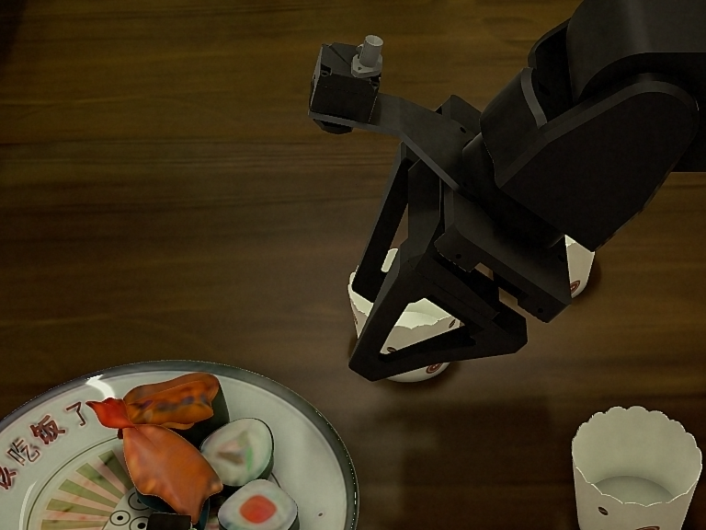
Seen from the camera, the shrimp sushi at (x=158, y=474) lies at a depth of 856 mm.
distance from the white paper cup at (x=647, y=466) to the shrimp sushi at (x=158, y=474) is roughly 231 mm
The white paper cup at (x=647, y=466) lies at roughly 885 mm from the camera.
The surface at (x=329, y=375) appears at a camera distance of 956 mm.
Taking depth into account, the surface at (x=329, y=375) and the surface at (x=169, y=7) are 369 mm apart.
